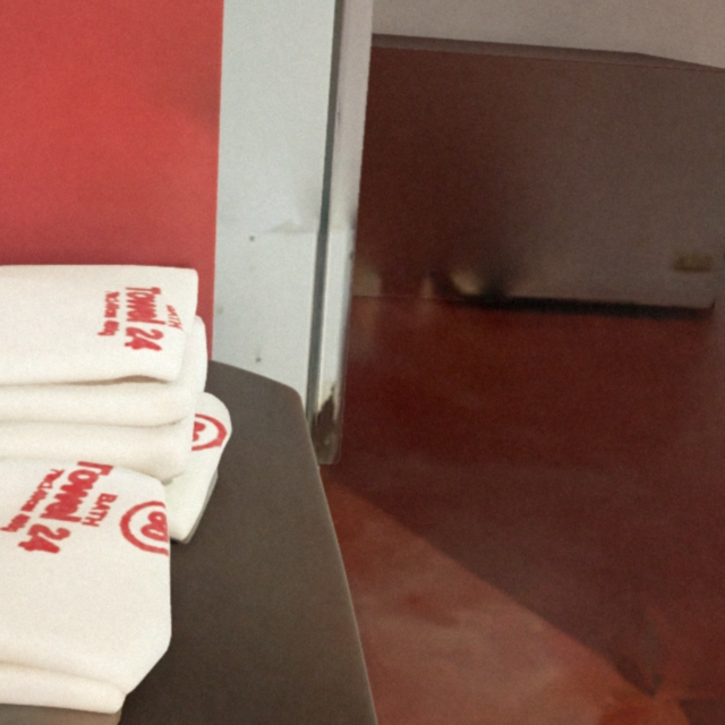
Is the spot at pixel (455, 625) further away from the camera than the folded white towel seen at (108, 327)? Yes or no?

yes

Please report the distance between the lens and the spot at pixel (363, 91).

2.18 metres

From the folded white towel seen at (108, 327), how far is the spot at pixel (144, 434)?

0.11 metres

